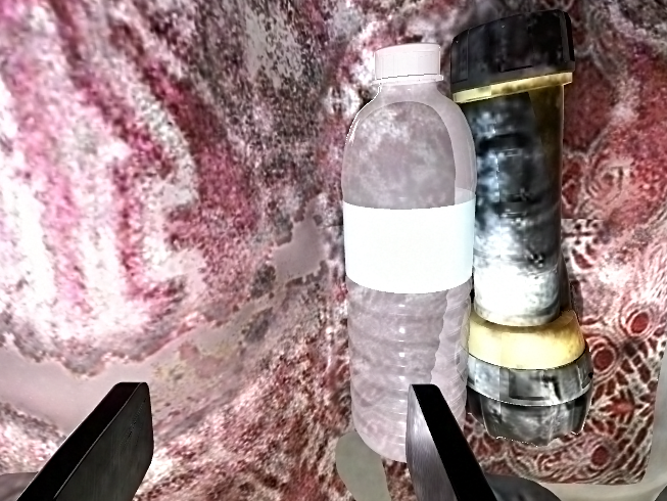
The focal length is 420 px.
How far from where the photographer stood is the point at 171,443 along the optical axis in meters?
0.168

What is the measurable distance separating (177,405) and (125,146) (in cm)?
9.9

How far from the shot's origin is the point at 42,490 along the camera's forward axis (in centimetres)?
6.6

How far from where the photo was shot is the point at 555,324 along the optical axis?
20.8 centimetres

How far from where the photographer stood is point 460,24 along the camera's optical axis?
0.194 meters

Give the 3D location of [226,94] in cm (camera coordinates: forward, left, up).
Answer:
(14.3, 3.7, 5.4)

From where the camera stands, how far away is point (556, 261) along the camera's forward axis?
20.4 cm

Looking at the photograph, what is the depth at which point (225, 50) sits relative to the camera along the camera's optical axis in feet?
0.454

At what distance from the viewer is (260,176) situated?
0.547 feet

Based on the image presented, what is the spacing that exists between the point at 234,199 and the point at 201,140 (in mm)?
26

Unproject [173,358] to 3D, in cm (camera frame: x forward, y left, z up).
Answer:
(15.2, 5.9, -3.9)

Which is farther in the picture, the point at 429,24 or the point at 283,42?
the point at 429,24

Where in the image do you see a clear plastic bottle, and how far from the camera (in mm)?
(414,181), 169 mm

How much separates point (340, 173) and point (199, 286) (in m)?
0.090

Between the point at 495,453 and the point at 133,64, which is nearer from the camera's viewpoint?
the point at 133,64

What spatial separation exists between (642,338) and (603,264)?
0.064 meters

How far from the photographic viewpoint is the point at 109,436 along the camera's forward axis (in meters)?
0.081

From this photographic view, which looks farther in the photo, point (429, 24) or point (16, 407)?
point (429, 24)
